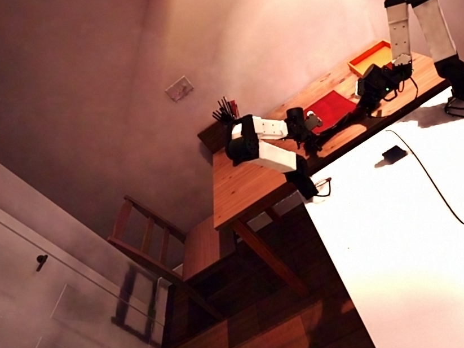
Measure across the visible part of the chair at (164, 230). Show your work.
Real span ~ 84.6 cm
Opposite edges: (124, 202), (240, 284)
Span in the image = sqrt((240 - 124)**2 + (284 - 202)**2) = 142 px
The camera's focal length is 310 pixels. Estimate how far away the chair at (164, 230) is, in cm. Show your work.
Distance from the camera = focal length * real span / span in the image = 310 * 84.6 / 142 = 184.7 cm
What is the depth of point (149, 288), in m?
2.373
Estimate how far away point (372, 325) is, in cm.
68.6
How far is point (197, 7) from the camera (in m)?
1.610
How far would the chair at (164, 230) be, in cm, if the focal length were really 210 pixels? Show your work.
Distance from the camera = focal length * real span / span in the image = 210 * 84.6 / 142 = 125.1 cm
